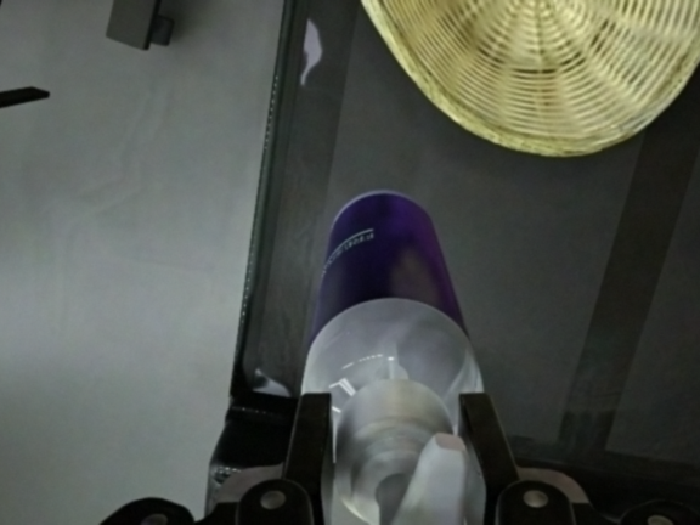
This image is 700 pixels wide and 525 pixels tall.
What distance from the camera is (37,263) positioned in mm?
1262

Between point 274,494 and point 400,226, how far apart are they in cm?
14.5

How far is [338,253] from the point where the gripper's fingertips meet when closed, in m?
0.090

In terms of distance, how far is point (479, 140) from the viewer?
36.9cm

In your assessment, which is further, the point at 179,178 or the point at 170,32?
the point at 179,178

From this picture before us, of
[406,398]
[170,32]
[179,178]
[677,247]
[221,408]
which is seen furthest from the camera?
[221,408]

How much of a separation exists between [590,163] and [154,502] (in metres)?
0.315

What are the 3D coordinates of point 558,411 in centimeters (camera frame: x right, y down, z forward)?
(12.3, 8.8, 41.2)

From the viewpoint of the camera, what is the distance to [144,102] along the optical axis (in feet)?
3.863

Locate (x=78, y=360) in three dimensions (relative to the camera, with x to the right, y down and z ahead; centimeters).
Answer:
(-50.3, 18.1, 131.4)

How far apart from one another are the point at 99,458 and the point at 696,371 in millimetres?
1230

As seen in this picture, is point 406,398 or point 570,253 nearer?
point 406,398

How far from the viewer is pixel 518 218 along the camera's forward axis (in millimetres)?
380

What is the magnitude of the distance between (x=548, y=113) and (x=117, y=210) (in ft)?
3.375

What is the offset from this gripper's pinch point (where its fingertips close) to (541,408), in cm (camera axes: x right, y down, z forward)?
(10.3, 4.9, 25.0)

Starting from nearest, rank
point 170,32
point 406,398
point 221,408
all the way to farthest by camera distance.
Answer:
point 406,398 → point 170,32 → point 221,408

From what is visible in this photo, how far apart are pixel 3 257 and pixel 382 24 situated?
45.33 inches

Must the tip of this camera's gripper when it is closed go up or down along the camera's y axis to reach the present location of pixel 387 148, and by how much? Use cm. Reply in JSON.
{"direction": "up", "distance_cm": 9.8}

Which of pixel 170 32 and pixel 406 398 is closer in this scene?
pixel 406 398

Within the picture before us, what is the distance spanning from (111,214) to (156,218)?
78 millimetres

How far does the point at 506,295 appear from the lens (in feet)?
1.289

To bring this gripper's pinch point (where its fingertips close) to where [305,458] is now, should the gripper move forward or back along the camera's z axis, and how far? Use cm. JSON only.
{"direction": "back", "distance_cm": 3.0}

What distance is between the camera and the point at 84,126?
119.2 cm

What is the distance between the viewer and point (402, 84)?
1.189 feet

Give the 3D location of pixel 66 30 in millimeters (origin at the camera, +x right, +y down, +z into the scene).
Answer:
(-459, -375, 1149)

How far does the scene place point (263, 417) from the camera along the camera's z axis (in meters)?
0.395

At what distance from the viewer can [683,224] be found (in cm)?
37.8
